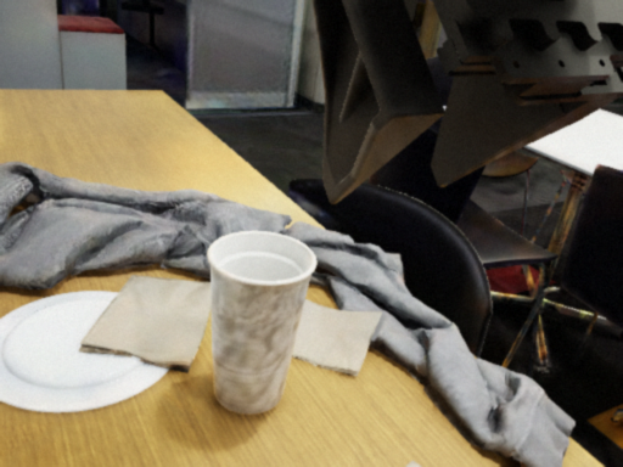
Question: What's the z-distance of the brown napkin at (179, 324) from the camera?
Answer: Around 24.0in.

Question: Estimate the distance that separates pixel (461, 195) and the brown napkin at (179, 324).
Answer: Around 36.6in.

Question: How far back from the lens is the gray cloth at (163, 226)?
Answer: Around 29.3in.

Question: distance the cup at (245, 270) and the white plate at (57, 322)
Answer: Around 8.4in.

